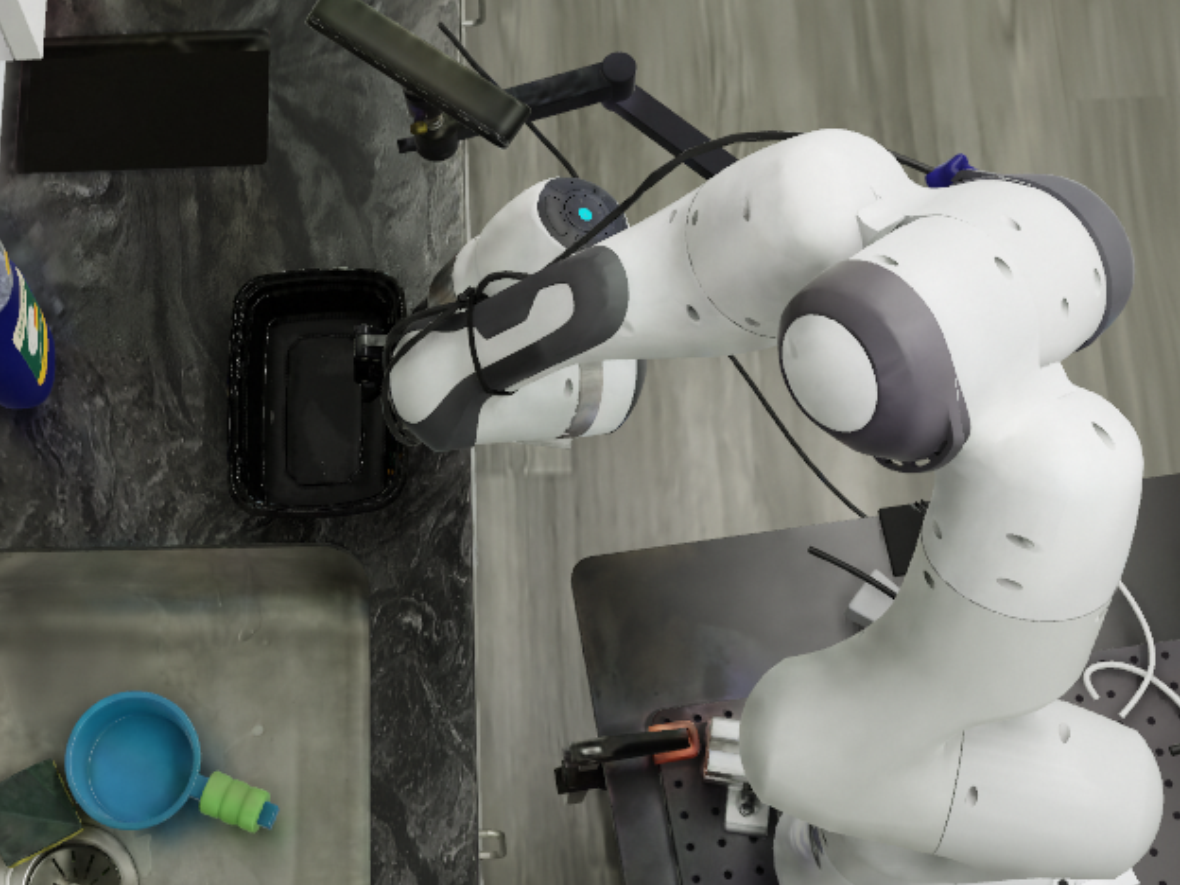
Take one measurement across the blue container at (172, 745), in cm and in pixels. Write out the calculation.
Physical size: about 9.9 cm
Edges: (171, 816), (173, 701)
Size in the image = sqrt((173 - 171)^2 + (816 - 701)^2) = 115 px
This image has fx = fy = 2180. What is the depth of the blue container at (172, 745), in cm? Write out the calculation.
Distance from the camera = focal length * physical size / size in the image = 2180 * 9.9 / 115 = 187.7 cm
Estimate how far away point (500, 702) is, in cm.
266.0
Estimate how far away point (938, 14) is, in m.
2.98
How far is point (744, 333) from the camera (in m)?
1.32
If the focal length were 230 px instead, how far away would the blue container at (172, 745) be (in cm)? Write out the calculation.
Distance from the camera = focal length * physical size / size in the image = 230 * 9.9 / 115 = 19.8 cm
